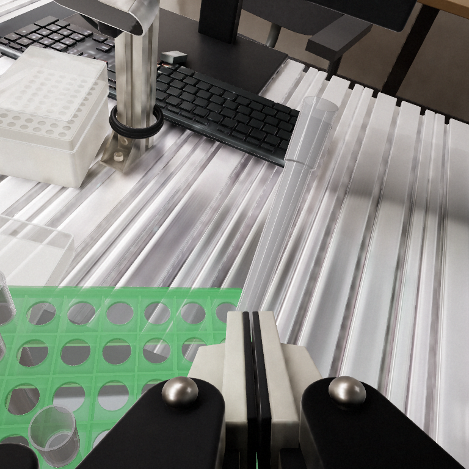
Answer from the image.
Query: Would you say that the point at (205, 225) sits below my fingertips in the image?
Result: no
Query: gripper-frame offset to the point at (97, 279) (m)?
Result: left 0.121 m, down 0.079 m, forward 0.242 m
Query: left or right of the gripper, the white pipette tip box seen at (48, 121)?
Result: left
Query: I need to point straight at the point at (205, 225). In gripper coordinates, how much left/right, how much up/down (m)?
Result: left 0.034 m, down 0.053 m
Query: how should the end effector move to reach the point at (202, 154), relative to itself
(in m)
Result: left 0.042 m, up 0.013 m, forward 0.409 m
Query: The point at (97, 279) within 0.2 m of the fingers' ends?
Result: no
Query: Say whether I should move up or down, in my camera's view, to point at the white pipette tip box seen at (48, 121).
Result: up
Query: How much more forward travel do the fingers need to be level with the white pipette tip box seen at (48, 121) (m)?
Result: 0.283 m
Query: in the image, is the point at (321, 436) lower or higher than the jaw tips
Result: lower
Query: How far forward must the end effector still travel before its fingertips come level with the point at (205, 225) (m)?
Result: 0.332 m
